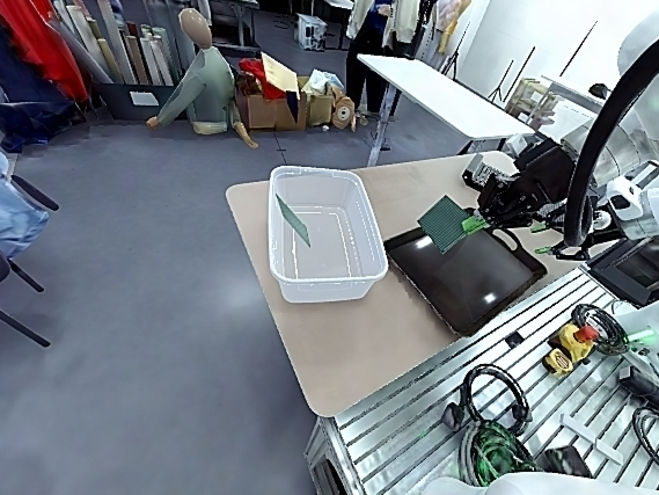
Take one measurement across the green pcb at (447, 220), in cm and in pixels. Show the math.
Actual size ≈ 7.9 cm
Edge pixels: (429, 237), (461, 209)
Size in the image = √((461 - 429)² + (237 - 209)²) = 43 px
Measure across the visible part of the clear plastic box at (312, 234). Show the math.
Actual size ≈ 22.1 cm
Edge pixels: (268, 234), (379, 234)
Size in the image = 379 - 268 = 111 px
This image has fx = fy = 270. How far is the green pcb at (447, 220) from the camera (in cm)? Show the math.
Depth = focal length × actual size / size in the image = 270 × 7.9 / 43 = 49.6 cm
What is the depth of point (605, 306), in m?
0.931
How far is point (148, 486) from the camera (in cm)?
94.1
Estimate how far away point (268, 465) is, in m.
1.045
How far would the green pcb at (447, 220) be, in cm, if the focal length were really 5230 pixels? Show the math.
Depth = focal length × actual size / size in the image = 5230 × 7.9 / 43 = 960.9 cm
